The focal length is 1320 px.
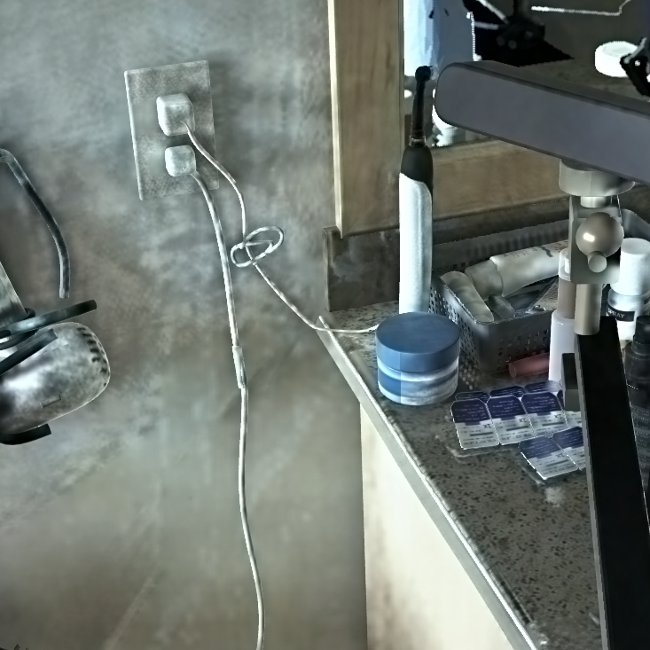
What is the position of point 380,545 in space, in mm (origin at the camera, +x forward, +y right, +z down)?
(1338, 57, 225)

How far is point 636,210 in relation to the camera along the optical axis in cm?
128.8

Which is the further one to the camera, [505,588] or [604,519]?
[505,588]

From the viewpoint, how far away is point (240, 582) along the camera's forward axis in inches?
54.26

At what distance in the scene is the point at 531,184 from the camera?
48.62 inches

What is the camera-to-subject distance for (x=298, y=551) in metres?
1.382

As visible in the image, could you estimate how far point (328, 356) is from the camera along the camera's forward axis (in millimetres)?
1277

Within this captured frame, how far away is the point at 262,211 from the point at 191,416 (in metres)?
0.218

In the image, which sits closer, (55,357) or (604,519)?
(604,519)

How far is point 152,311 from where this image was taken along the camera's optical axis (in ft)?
3.926

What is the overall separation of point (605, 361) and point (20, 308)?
2.135 ft

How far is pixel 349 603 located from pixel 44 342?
52.0cm

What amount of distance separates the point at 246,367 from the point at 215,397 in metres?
0.042

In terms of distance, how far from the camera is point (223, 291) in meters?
1.209

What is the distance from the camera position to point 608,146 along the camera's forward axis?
0.570m

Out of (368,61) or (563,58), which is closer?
(368,61)

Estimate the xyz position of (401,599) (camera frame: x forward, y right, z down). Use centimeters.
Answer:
(129.9, 7.6, 27.2)

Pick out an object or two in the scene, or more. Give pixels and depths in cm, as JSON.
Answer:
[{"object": "electric toothbrush", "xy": [416, 233], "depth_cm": 112.4}, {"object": "wall mounted hair dryer", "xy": [31, 397], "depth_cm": 111.6}]
